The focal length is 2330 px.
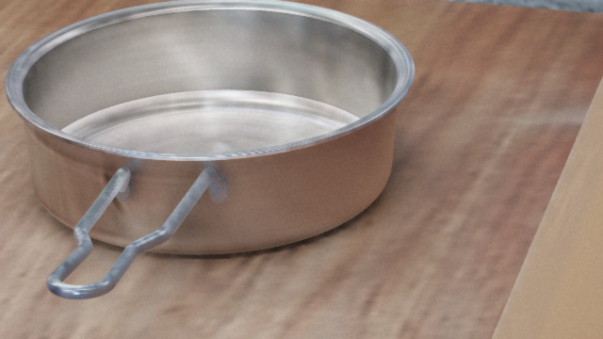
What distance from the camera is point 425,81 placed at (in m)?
0.633

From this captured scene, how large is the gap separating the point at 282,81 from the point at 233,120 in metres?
0.017

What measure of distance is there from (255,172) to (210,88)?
0.091 meters

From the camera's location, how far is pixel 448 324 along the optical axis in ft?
1.676

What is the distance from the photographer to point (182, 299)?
52.4 cm

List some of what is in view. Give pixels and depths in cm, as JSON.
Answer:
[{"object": "silver metal vessel", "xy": [110, 144], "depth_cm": 59.9}]

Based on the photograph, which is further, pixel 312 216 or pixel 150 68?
pixel 150 68

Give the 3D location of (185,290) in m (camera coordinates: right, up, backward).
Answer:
(-0.026, -0.027, -0.528)

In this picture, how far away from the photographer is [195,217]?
1.756ft

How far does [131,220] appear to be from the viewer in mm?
539

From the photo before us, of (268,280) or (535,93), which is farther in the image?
(535,93)

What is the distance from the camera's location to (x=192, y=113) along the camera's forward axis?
0.615m

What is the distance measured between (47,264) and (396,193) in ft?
0.291

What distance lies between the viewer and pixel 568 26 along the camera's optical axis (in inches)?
26.25

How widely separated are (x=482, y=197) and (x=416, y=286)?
0.049 metres

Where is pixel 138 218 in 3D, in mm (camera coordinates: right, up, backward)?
(-38, -11, -538)

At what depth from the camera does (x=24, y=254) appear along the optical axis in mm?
546

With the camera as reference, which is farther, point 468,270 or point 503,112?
point 503,112
